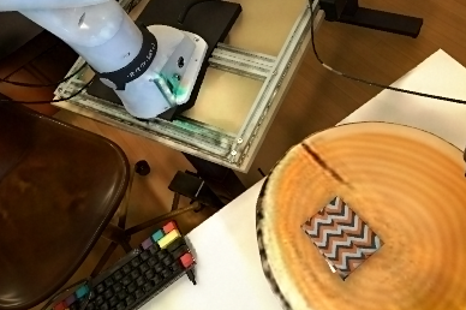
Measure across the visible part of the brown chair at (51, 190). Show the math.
Physical size ≈ 52.8 cm
Opposite edges: (51, 116), (51, 296)
Size in pixels = 296 - 116 = 180 px
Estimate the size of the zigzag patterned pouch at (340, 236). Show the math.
Physical size ≈ 9.7 cm
Opposite edges: (318, 212), (362, 261)
Size in pixels = √((362 - 318)² + (261 - 212)²) = 66 px
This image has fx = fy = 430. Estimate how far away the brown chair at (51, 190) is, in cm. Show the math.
Distance from the camera = focal length · physical size / size in pixels = 430 · 52.8 / 180 = 126.1 cm
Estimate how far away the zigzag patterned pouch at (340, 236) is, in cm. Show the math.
Distance from the camera = focal length · physical size / size in pixels = 430 · 9.7 / 66 = 63.2 cm
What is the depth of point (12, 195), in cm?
131.4
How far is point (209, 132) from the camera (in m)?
0.87
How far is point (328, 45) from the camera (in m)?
1.88
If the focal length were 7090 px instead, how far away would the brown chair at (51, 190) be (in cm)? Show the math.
Distance from the camera = focal length · physical size / size in pixels = 7090 · 52.8 / 180 = 2079.7 cm
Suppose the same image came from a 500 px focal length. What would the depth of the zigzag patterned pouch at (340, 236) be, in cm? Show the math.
Distance from the camera = focal length · physical size / size in pixels = 500 · 9.7 / 66 = 73.5 cm
